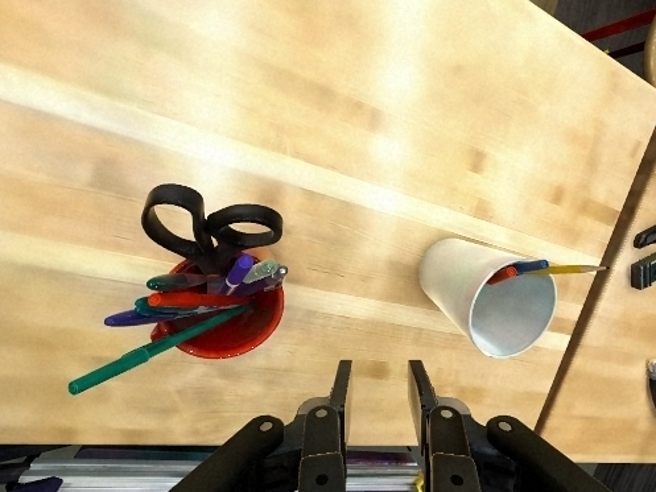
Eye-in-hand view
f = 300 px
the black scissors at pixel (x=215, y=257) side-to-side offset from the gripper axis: left by 0.109m
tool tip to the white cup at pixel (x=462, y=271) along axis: 0.138m
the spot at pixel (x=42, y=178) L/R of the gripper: left
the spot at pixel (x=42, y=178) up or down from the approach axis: up
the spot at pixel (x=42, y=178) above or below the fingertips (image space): above
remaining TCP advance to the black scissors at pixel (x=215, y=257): 0.051m
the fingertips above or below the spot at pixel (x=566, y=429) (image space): above
